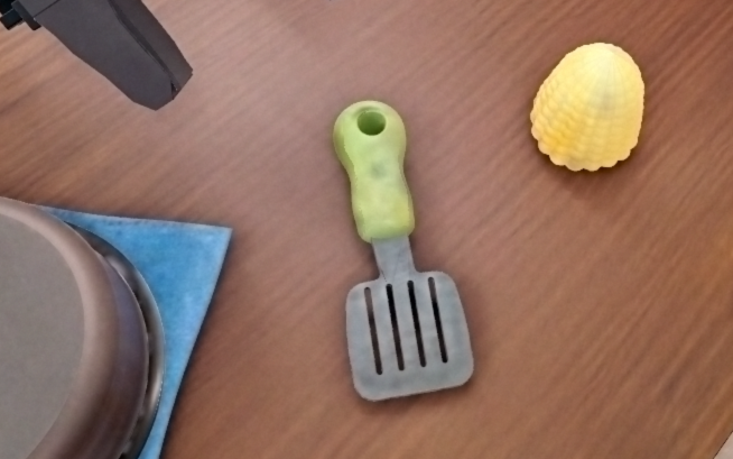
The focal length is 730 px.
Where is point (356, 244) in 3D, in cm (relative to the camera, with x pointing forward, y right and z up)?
(23.1, -0.3, -0.4)

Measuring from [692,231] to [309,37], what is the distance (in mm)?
148

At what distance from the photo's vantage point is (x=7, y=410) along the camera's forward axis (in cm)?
17.4

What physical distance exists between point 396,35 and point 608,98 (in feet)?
0.280

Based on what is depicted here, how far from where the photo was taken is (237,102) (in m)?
0.253

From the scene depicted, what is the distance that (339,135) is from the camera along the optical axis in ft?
0.752

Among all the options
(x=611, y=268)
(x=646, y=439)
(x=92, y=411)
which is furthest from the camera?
(x=611, y=268)

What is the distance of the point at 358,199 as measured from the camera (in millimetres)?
224

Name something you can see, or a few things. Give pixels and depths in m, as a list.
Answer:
- green handled spatula (378,145): 0.226 m

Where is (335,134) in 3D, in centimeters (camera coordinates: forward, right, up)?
(23.1, -1.0, 3.0)

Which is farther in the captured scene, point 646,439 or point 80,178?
point 80,178

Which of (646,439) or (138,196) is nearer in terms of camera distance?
(646,439)

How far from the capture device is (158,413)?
0.670 ft

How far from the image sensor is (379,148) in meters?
0.226

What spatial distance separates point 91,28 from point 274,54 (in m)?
0.085

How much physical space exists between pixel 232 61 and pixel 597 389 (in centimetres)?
16.3

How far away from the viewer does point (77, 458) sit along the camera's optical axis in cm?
17.7

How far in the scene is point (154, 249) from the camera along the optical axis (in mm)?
224
